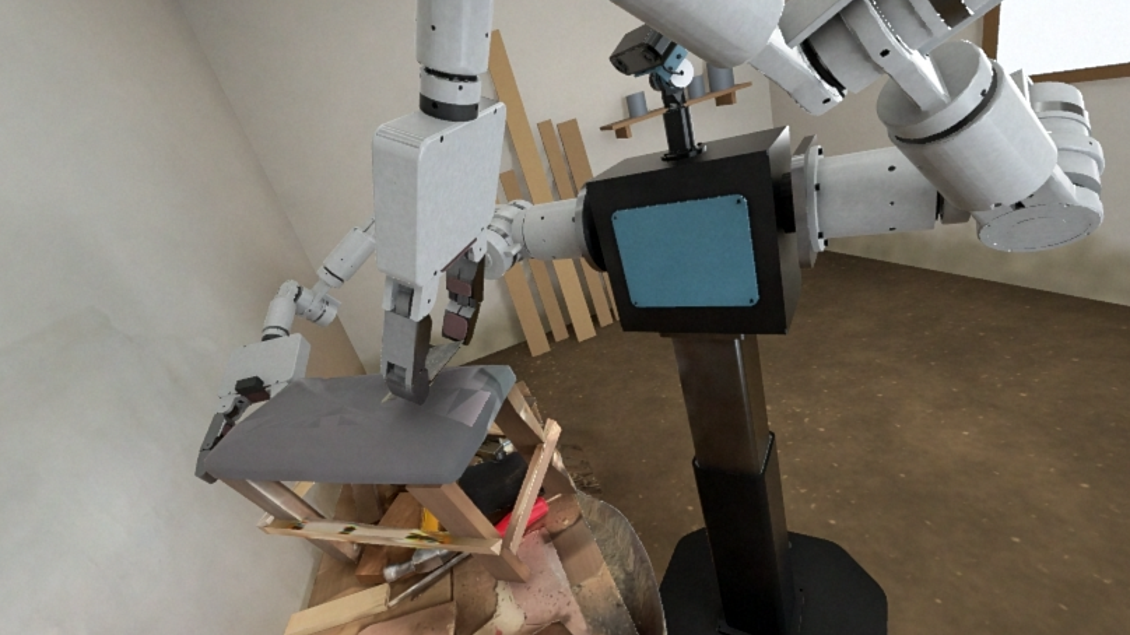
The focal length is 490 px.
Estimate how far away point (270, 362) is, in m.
0.999
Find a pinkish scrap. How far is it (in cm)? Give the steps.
Pixel: (560, 602)
Endpoints: (517, 605), (568, 583)
Span in the image = sqrt((568 - 517)^2 + (605 - 583)^2) = 56 px
Actual span: about 7.2 cm
Depth = focal length * actual span / span in the image = 490 * 7.2 / 56 = 63.0 cm
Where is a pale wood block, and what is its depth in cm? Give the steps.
Pixel: (358, 610)
Endpoints: (285, 630), (390, 595)
Span in the image = sqrt((390 - 285)^2 + (630 - 595)^2) = 111 px
Actual span: about 15.3 cm
Depth = focal length * actual span / span in the image = 490 * 15.3 / 111 = 67.5 cm
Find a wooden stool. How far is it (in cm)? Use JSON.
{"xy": [320, 424], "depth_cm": 60.3}
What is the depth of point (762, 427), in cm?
95.8
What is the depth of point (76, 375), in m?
1.122
